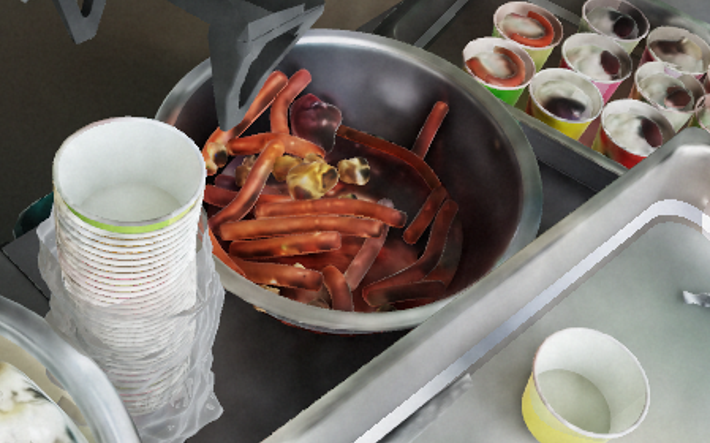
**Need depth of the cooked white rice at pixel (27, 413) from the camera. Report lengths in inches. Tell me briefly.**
It's 21.8 in away.

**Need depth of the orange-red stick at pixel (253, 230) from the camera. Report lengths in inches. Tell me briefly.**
It's 30.2 in away.

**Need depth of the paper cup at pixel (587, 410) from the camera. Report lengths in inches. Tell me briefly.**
It's 25.8 in away.

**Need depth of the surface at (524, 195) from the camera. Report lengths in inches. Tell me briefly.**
It's 31.2 in away.

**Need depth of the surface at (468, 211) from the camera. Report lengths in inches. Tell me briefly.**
It's 34.7 in away.

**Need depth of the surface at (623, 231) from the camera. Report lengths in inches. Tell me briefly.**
It's 30.5 in away.

